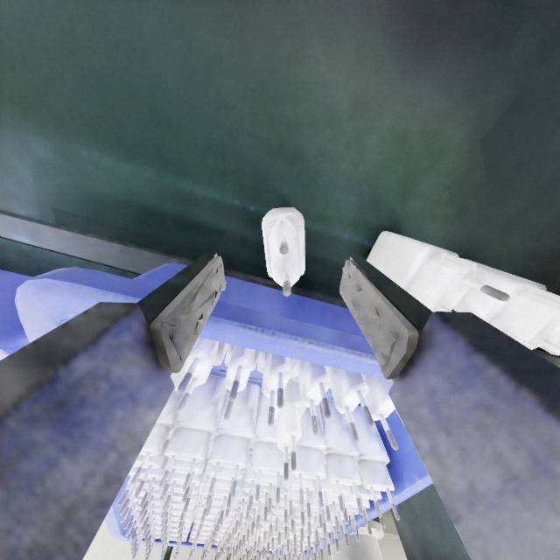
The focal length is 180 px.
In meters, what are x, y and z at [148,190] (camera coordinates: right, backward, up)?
(-0.106, -0.142, 0.072)

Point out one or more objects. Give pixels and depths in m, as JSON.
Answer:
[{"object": "white plastic block", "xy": [227, 449], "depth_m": 0.167}, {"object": "white charger", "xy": [282, 233], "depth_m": 0.082}]

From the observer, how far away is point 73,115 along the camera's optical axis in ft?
0.402

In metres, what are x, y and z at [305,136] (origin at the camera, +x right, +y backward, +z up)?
(0.018, -0.126, 0.102)

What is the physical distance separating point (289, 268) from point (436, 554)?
510 millimetres

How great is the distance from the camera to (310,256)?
16.4cm

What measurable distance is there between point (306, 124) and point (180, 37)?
0.291ft

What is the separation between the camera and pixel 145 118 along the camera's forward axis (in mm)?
123

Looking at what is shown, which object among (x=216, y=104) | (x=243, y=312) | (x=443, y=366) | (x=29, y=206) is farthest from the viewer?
(x=29, y=206)

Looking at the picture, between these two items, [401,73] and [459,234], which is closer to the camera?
[401,73]

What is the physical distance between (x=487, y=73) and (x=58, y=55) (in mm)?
270

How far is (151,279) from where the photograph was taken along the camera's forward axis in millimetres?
128

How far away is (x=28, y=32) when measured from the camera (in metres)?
0.106

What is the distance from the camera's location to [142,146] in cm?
13.0

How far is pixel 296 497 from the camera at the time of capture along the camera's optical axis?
19.6 centimetres

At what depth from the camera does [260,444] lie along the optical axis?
0.179 m

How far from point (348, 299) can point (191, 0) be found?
0.610 feet

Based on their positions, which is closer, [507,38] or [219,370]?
[507,38]
